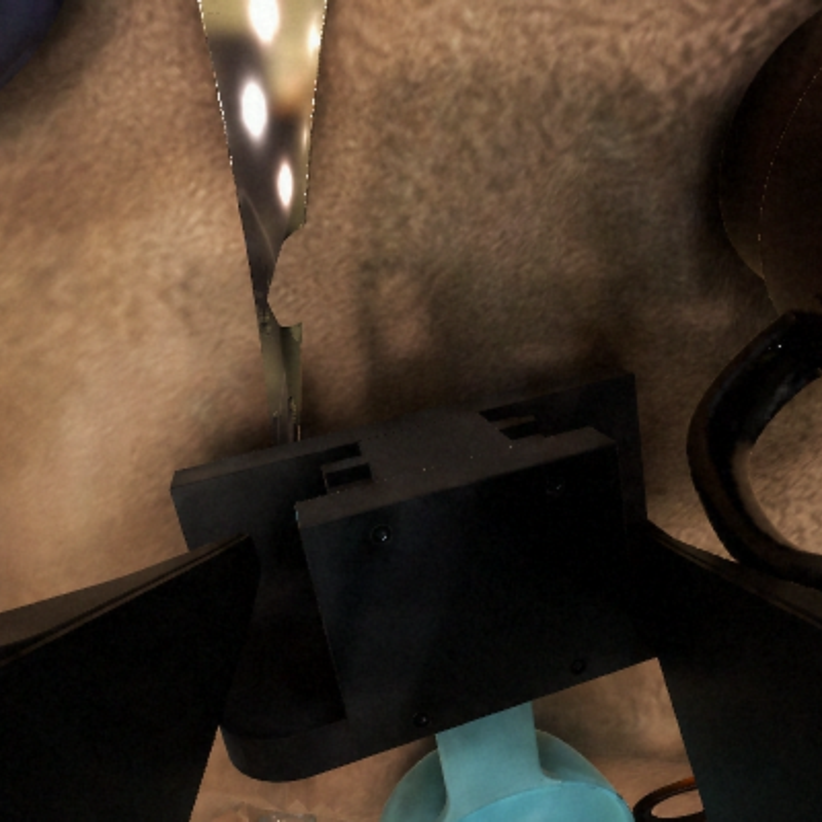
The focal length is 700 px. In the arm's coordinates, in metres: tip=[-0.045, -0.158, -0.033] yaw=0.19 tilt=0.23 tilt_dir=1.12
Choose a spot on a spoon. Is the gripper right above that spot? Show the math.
Spoon: at (253, 56)
Where the gripper would land: (436, 490)
Gap right in the image ≈ -0.028 m
Gap up in the image ≈ 0.082 m
Image right, in the arm's axes = (cos(yaw), sin(yaw)) = (cos(0.19), sin(0.19)) = (0.982, 0.189)
Image up, in the arm's axes = (-sin(yaw), cos(yaw)) = (-0.189, 0.982)
Move = gap right × image right + gap up × image up = -0.028 × (0.982, 0.189) + 0.082 × (-0.189, 0.982) = (-0.043, 0.075) m
Goal = tip + move = (-0.045, -0.158) + (-0.043, 0.075) = (-0.088, -0.083) m
Length of the move = √((-0.043)² + 0.075²) = 0.086 m
Lined up (within 0.02 m)? 0.086 ≥ 0.02, so no
